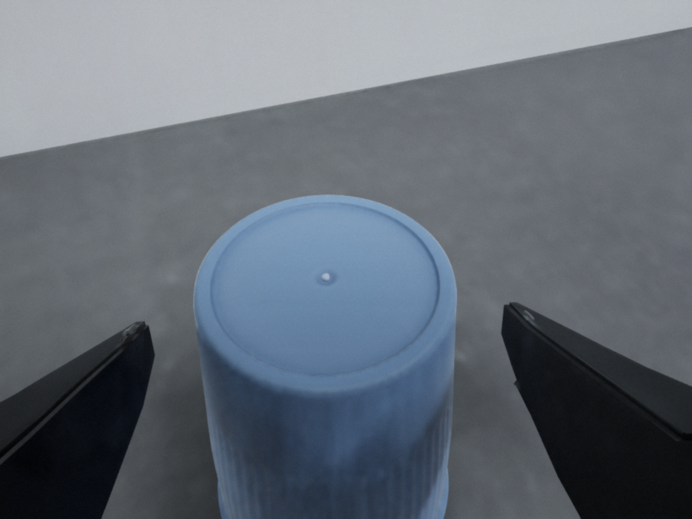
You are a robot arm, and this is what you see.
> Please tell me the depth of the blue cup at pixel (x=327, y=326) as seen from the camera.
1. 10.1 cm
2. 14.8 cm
1
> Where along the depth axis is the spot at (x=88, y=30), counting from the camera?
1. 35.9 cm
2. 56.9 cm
1
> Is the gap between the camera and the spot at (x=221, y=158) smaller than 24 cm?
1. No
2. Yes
1
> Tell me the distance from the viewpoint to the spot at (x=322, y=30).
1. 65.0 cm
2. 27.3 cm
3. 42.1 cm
3
